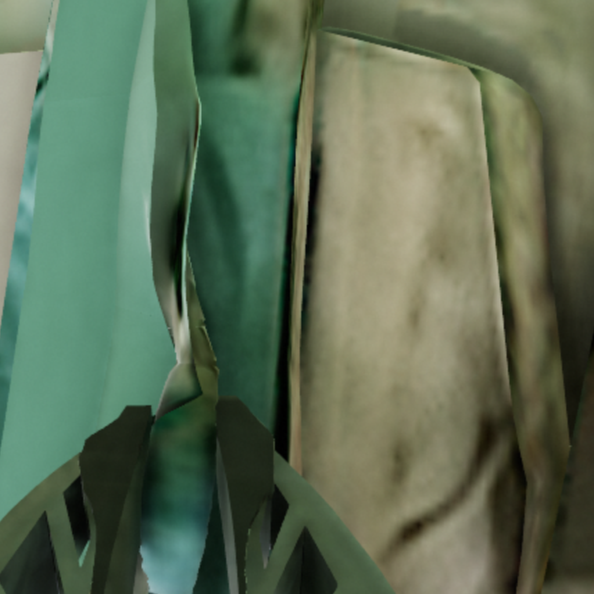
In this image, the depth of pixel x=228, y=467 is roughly 13 cm.
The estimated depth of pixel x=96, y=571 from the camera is 11 cm.
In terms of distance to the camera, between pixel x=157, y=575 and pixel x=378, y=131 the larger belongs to pixel x=378, y=131.
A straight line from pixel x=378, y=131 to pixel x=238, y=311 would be 4 cm long.
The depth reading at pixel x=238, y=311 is 17 cm.
